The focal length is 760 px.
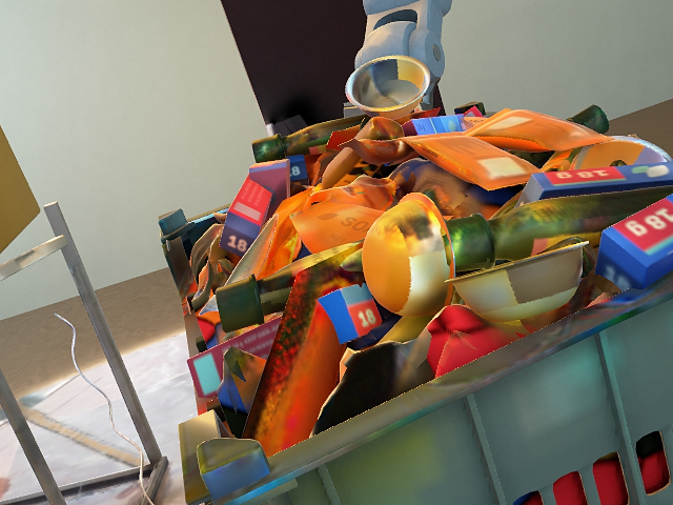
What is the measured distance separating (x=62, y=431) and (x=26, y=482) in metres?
0.260

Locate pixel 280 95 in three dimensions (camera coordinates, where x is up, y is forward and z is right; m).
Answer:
(0.328, 1.586, -0.117)

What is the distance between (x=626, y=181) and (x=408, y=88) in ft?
0.732

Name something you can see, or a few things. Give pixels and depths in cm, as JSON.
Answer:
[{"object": "soap packet", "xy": [508, 167], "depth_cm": 38.9}, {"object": "steel bowl", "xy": [390, 88], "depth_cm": 52.8}, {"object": "small box", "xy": [241, 238], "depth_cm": 44.4}]

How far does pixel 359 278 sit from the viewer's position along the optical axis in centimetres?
33.7

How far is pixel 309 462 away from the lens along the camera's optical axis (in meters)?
0.243

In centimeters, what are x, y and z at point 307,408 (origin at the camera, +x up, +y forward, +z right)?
(-6.5, 31.8, -1.2)

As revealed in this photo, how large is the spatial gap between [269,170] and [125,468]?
71.09 inches

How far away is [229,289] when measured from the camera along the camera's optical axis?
0.351m

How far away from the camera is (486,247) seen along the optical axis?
297mm

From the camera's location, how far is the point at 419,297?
0.992 ft

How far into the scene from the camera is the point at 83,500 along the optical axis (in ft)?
6.629

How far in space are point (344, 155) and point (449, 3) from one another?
51.6cm

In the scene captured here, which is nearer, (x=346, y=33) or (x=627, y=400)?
(x=627, y=400)

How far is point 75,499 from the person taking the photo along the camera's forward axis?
203.8 cm

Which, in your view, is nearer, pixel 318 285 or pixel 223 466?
pixel 223 466

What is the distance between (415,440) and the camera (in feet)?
0.850

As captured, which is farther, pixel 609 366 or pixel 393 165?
pixel 393 165
